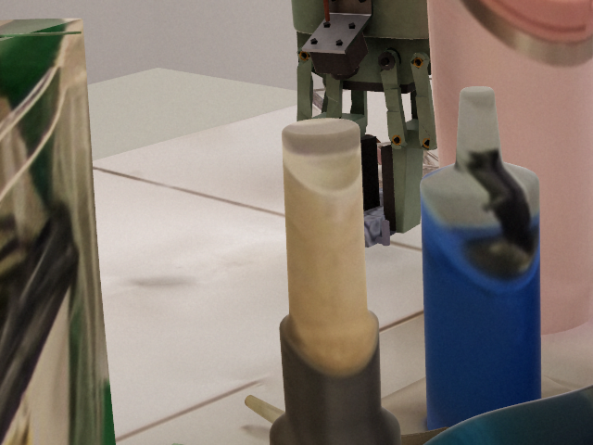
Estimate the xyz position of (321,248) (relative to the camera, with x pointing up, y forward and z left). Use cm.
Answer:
(-1.0, 63.8, -0.9)

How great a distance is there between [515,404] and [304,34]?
0.339 metres

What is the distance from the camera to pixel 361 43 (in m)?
0.947

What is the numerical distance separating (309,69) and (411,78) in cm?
6.4

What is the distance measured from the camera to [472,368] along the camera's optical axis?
0.719 metres

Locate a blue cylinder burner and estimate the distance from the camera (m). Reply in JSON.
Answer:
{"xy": [471, 261], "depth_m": 0.705}

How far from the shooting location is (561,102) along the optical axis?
82.8cm

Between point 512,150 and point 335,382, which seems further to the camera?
point 512,150

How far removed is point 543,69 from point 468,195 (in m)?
0.144

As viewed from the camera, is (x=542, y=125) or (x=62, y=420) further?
(x=542, y=125)

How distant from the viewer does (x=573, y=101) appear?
2.727 feet

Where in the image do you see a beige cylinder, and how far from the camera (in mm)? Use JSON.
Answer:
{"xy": [272, 411], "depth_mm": 761}

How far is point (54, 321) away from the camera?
681 millimetres

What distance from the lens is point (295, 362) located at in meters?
0.652

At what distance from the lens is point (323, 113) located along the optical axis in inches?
40.24

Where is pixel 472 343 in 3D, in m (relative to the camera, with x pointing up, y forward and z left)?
(-0.050, 0.716, -0.073)

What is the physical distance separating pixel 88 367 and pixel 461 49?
0.249 meters

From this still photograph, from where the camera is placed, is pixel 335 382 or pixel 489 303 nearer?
pixel 335 382

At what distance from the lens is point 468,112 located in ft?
2.314
